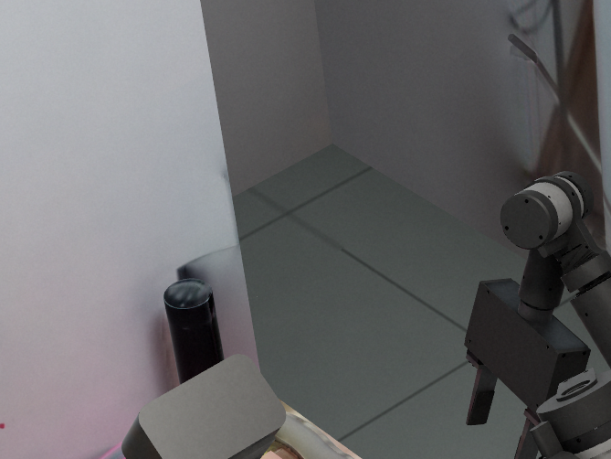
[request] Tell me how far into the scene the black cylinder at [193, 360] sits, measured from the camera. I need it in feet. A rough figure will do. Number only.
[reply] 8
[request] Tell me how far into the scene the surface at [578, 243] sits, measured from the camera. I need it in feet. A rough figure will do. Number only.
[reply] 7
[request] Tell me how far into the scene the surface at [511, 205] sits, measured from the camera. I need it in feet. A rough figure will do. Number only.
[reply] 7
